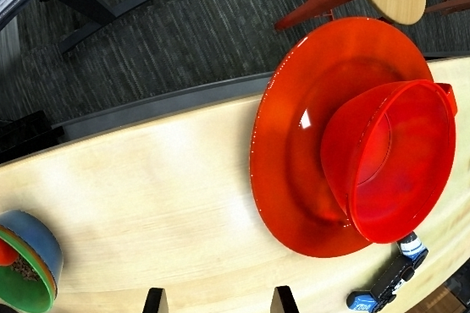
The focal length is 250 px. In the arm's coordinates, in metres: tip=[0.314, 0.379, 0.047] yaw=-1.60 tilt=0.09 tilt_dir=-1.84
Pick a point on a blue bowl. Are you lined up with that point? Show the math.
Blue bowl: at (42, 247)
Where the gripper would land: (202, 191)
Error right in the image ≈ -0.164 m
Error up in the image ≈ -0.049 m
Image right, in the arm's axes = (cos(yaw), sin(yaw)) = (cos(-1.60), sin(-1.60)) = (-0.029, -1.000)
Image up, in the arm's axes = (-sin(yaw), cos(yaw)) = (1.000, -0.029)
Move = error right · image right + error up · image up = -0.164 · (-0.029, -1.000) + (-0.049) · (1.000, -0.029) = (-0.044, 0.165) m
New position = tip + move = (0.314, 0.379) + (-0.044, 0.165) = (0.270, 0.544) m
Length of the move = √((-0.044)² + 0.165²) = 0.171 m
Lined up (within 0.02 m)? 0.171 ≥ 0.02, so no
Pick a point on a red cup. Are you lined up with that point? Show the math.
Red cup: at (395, 134)
Where the gripper would land: (202, 191)
Error right in the image ≈ 0.213 m
Error up in the image ≈ 0.053 m
Image right, in the arm's axes = (cos(yaw), sin(yaw)) = (cos(-1.60), sin(-1.60)) = (-0.029, -1.000)
Image up, in the arm's axes = (-sin(yaw), cos(yaw)) = (1.000, -0.029)
Move = error right · image right + error up · image up = 0.213 · (-0.029, -1.000) + 0.053 · (1.000, -0.029) = (0.047, -0.215) m
New position = tip + move = (0.314, 0.379) + (0.047, -0.215) = (0.361, 0.164) m
Length of the move = √(0.047² + (-0.215)²) = 0.220 m
Lined up (within 0.02 m)? 0.220 ≥ 0.02, so no
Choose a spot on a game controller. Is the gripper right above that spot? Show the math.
Game controller: at (356, 302)
Where the gripper would land: (202, 191)
Error right in the image ≈ 0.230 m
Error up in the image ≈ -0.207 m
Image right, in the arm's axes = (cos(yaw), sin(yaw)) = (cos(-1.60), sin(-1.60)) = (-0.029, -1.000)
Image up, in the arm's axes = (-sin(yaw), cos(yaw)) = (1.000, -0.029)
Move = error right · image right + error up · image up = 0.230 · (-0.029, -1.000) + (-0.207) · (1.000, -0.029) = (-0.214, -0.224) m
New position = tip + move = (0.314, 0.379) + (-0.214, -0.224) = (0.100, 0.155) m
Length of the move = √((-0.214)² + (-0.224)²) = 0.310 m
Lined up (within 0.02 m)? 0.310 ≥ 0.02, so no
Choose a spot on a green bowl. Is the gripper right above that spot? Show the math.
Green bowl: at (3, 279)
Where the gripper would land: (202, 191)
Error right in the image ≈ -0.251 m
Error up in the image ≈ -0.110 m
Image right, in the arm's axes = (cos(yaw), sin(yaw)) = (cos(-1.60), sin(-1.60)) = (-0.029, -1.000)
Image up, in the arm's axes = (-sin(yaw), cos(yaw)) = (1.000, -0.029)
Move = error right · image right + error up · image up = -0.251 · (-0.029, -1.000) + (-0.110) · (1.000, -0.029) = (-0.103, 0.254) m
New position = tip + move = (0.314, 0.379) + (-0.103, 0.254) = (0.211, 0.633) m
Length of the move = √((-0.103)² + 0.254²) = 0.274 m
Lined up (within 0.02 m)? 0.274 ≥ 0.02, so no
